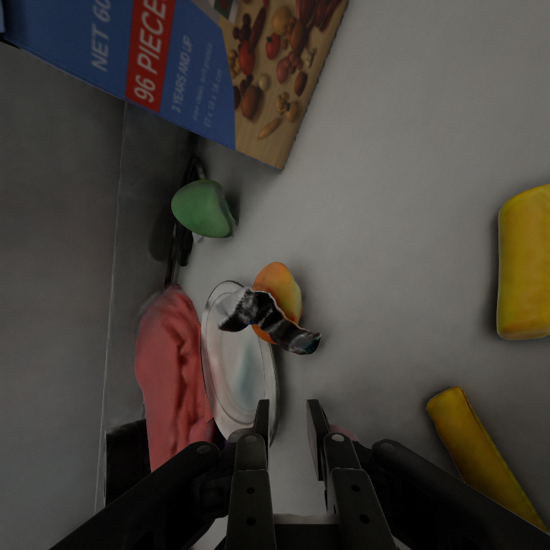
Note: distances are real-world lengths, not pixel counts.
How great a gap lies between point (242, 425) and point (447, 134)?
0.256 metres

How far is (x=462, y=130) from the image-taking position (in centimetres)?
10.0

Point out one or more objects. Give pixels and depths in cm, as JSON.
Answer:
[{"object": "orange toy fruit", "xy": [278, 288], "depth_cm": 14.0}, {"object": "green rounded toy", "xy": [209, 216], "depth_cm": 23.0}]

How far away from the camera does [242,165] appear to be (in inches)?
9.96

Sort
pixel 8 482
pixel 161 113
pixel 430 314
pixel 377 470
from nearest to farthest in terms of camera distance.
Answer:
pixel 377 470, pixel 430 314, pixel 161 113, pixel 8 482

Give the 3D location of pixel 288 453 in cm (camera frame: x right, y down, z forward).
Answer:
(1.1, 14.2, 17.8)

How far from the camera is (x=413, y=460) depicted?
83 millimetres

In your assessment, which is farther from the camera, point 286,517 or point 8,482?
point 8,482

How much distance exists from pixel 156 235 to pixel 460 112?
40.3 centimetres

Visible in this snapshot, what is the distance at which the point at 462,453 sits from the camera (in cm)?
8.8

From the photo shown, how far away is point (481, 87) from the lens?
0.313 ft

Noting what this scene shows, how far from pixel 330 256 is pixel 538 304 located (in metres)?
0.096

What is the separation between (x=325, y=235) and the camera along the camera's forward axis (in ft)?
0.517

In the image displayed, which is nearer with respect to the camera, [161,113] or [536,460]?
[536,460]

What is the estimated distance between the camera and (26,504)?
0.522 metres

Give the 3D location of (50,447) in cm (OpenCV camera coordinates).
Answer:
(-48.6, 37.3, 48.6)

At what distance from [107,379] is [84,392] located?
62 millimetres

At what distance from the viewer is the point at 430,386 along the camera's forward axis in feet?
0.348
